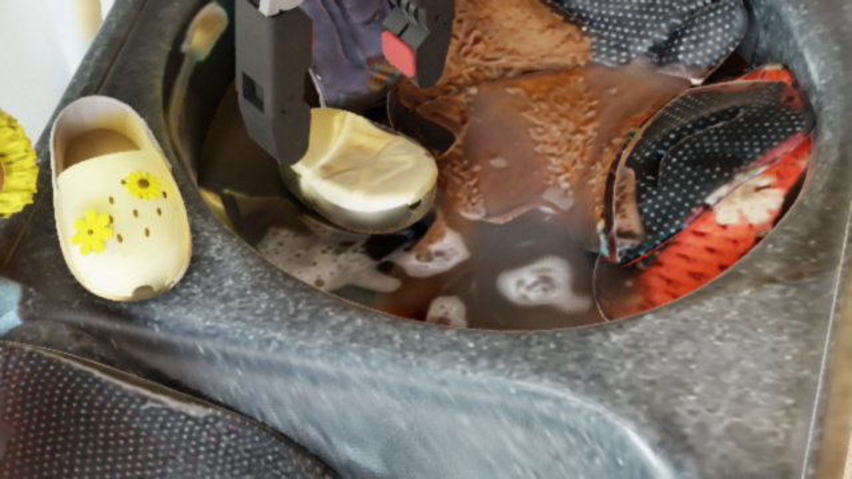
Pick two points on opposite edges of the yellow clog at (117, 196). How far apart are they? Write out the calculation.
Real span: about 8.2 cm
Opposite edges: (54, 211), (175, 184)
Span in pixels = sqrt((175 - 54)^2 + (211 - 184)^2) = 124 px
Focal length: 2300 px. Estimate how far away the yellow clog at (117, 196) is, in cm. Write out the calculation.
Depth = focal length * real span / span in pixels = 2300 * 8.2 / 124 = 152.1 cm
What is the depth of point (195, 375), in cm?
150.3
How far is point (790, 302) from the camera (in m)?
1.522
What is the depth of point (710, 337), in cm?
149.8
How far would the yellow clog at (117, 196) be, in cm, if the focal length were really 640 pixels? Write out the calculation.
Depth = focal length * real span / span in pixels = 640 * 8.2 / 124 = 42.3 cm
